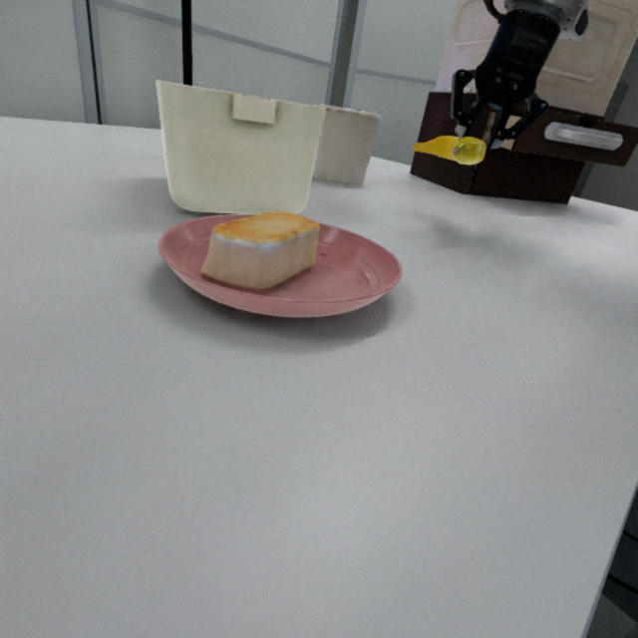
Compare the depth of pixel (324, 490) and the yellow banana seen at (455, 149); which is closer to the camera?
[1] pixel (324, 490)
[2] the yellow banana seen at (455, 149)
[1]
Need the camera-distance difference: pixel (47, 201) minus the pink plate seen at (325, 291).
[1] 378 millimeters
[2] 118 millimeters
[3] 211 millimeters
[2]
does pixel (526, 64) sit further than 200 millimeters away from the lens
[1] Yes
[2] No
[1]
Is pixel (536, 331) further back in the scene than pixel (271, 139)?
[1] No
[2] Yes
[1]
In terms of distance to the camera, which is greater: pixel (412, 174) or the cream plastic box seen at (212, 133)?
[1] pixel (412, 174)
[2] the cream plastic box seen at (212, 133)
[1]
